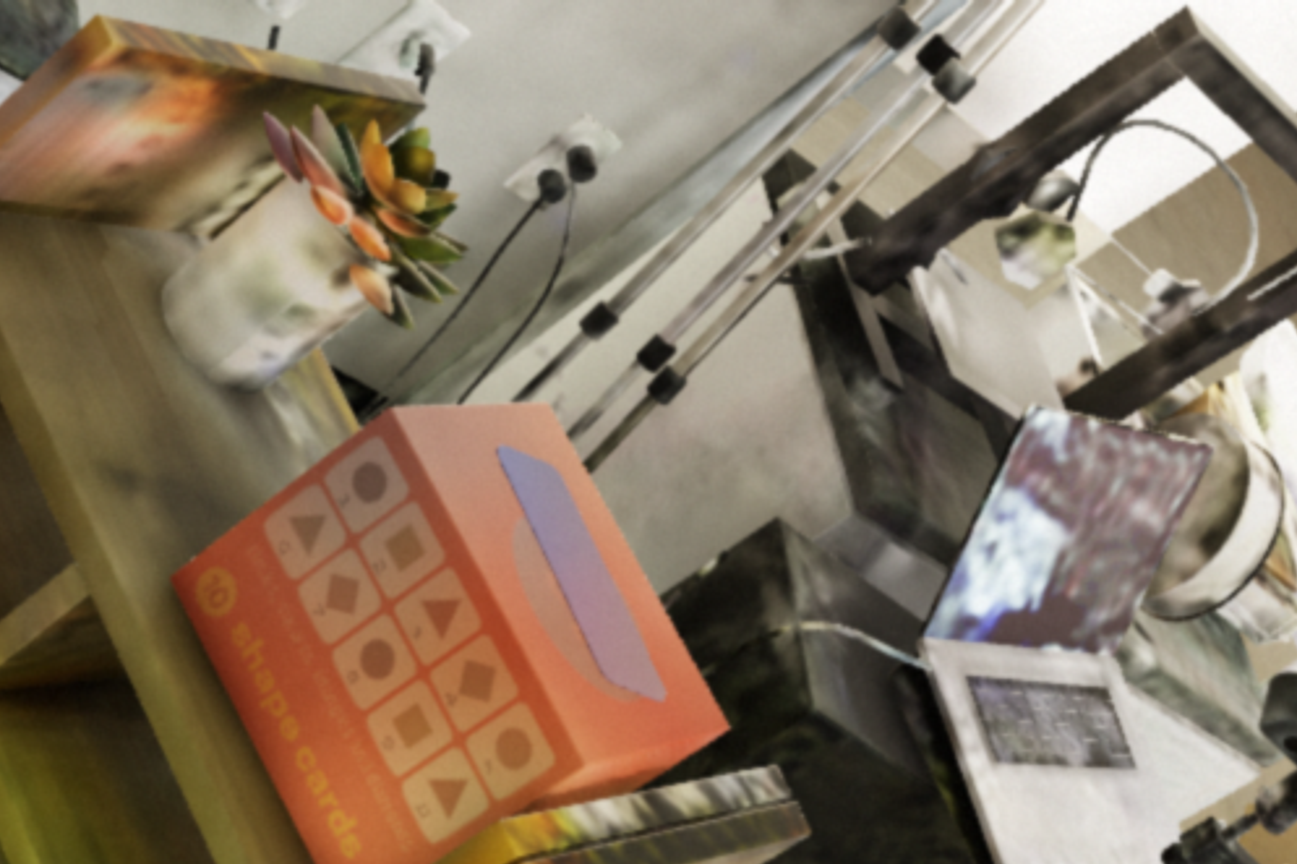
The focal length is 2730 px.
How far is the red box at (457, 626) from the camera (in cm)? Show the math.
Actual span ≈ 13.7 cm
Opposite edges: (250, 733), (625, 540)
Span in pixels = √((625 - 250)² + (733 - 540)²) = 422 px
Depth = focal length × actual span / span in pixels = 2730 × 13.7 / 422 = 88.6 cm
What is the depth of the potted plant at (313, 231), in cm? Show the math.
Actual span ≈ 11.1 cm
Opposite edges: (161, 292), (451, 177)
Span in pixels = √((451 - 161)² + (292 - 177)²) = 312 px
Depth = focal length × actual span / span in pixels = 2730 × 11.1 / 312 = 97.1 cm
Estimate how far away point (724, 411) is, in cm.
269.5
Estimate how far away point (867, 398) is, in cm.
256.9
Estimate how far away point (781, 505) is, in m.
2.587
